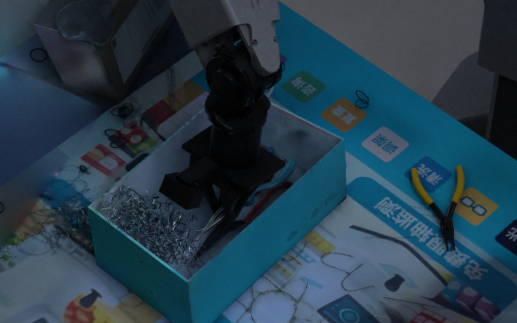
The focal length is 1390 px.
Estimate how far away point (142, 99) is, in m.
1.831
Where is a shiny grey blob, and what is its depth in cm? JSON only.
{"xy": [97, 34], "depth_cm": 174.5}
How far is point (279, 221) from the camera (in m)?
1.606
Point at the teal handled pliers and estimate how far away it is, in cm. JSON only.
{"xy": [279, 178], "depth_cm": 167.8}
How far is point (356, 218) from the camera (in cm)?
169.5
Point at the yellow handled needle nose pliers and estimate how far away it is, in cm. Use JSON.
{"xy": [447, 221], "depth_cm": 167.7}
